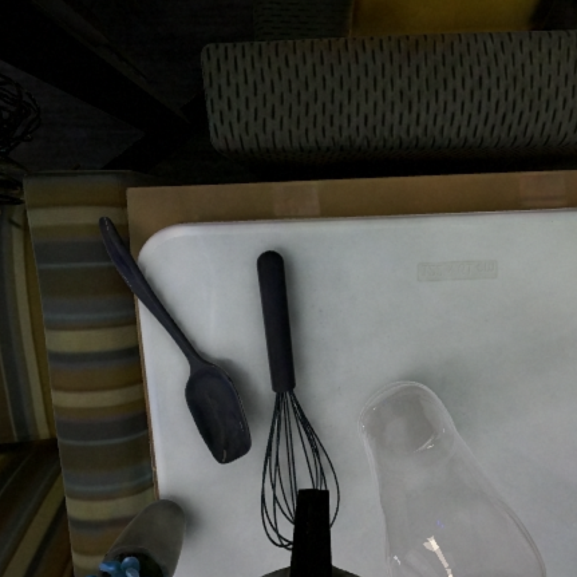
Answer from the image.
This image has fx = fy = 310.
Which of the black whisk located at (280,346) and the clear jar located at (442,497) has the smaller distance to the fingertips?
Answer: The clear jar.
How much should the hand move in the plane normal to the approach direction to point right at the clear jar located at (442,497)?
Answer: 2.8in right / 1.9in down.
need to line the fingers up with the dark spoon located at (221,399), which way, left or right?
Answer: Left.
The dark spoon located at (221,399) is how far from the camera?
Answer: About 11.4in.
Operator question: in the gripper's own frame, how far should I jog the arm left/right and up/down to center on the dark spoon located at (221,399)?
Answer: 3.6in left / 2.5in down.
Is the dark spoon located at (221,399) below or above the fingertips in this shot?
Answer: Above.
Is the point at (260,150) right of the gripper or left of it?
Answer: Left.
